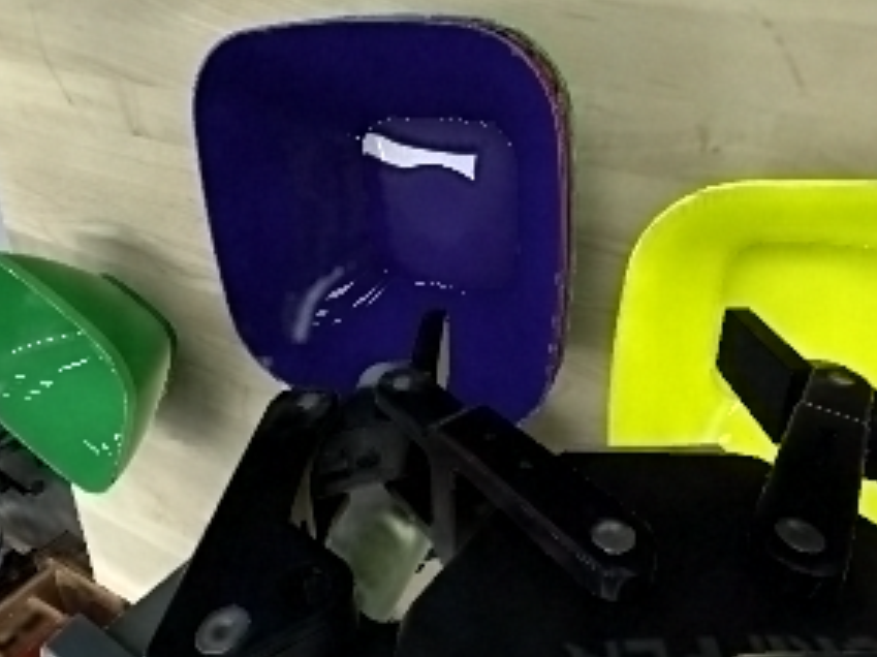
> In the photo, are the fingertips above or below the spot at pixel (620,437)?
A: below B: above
B: above
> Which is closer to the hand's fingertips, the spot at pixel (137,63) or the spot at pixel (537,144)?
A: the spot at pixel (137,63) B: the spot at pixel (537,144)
B: the spot at pixel (537,144)
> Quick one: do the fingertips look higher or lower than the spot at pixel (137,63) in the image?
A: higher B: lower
B: lower
